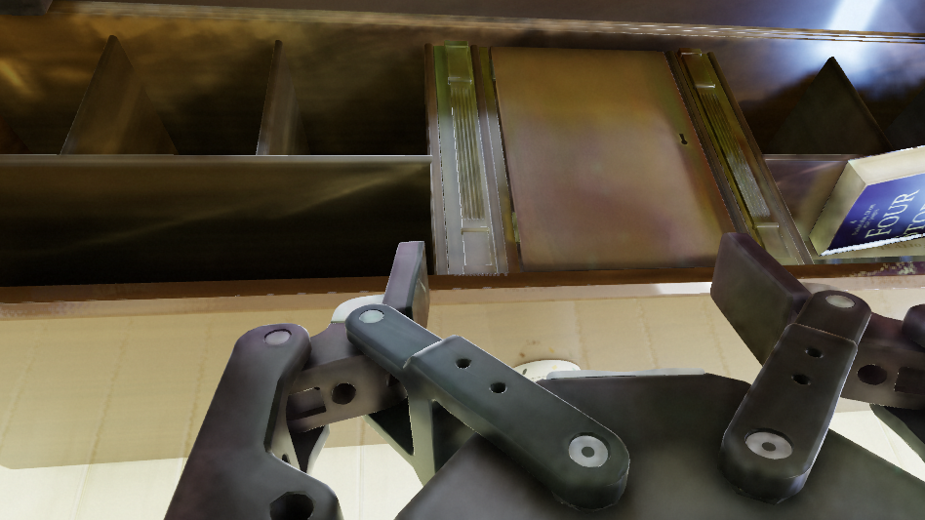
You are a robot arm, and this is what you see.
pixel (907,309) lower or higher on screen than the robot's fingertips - lower
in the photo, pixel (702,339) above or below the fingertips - below
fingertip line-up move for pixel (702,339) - right: 13.2cm, down: 15.1cm
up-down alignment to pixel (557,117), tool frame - down: 2.1cm
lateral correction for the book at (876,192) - right
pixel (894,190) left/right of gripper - right
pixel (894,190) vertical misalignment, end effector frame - down: 6.8cm
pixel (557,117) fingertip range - 27.4cm
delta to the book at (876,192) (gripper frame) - right: 27.6cm, down: 6.9cm, forward: 23.0cm
